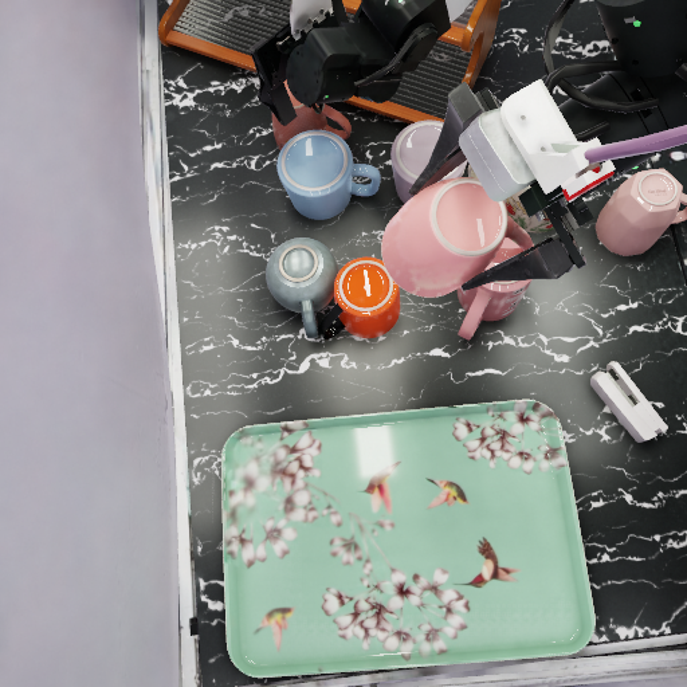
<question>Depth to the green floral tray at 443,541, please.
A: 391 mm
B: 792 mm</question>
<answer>B</answer>
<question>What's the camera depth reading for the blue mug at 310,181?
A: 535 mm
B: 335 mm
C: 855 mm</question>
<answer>C</answer>
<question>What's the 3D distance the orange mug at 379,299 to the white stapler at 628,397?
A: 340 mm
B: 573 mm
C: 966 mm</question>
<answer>A</answer>
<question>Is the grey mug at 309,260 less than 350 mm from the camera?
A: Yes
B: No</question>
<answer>B</answer>
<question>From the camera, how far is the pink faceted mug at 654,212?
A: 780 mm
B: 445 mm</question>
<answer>A</answer>
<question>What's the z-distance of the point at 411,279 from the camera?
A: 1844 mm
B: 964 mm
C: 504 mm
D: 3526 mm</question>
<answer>C</answer>
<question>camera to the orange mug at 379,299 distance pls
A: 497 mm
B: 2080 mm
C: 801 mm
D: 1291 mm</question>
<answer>C</answer>
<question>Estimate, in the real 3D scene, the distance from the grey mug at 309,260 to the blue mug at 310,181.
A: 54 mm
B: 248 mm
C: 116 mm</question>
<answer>C</answer>
